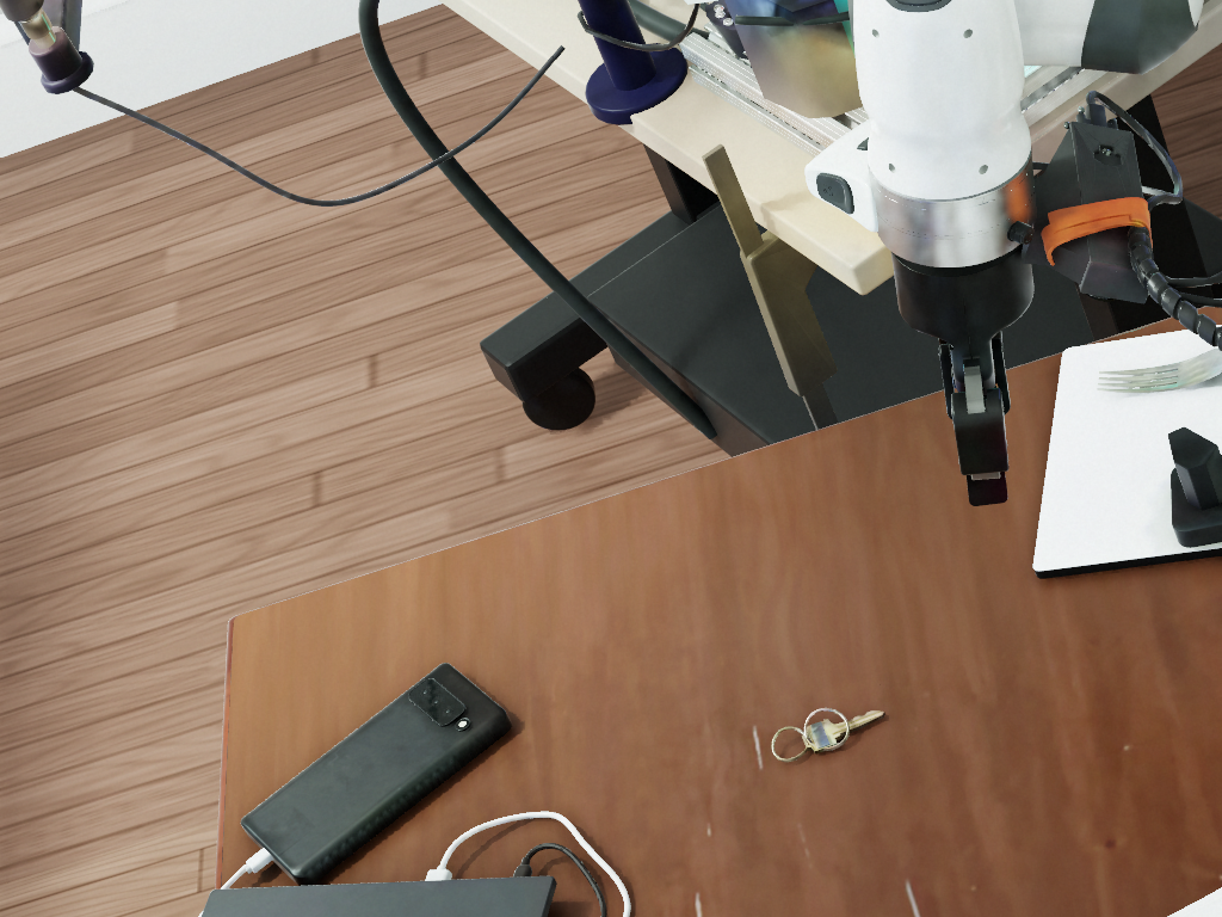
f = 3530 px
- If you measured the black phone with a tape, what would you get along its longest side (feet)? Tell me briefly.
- around 0.5 ft
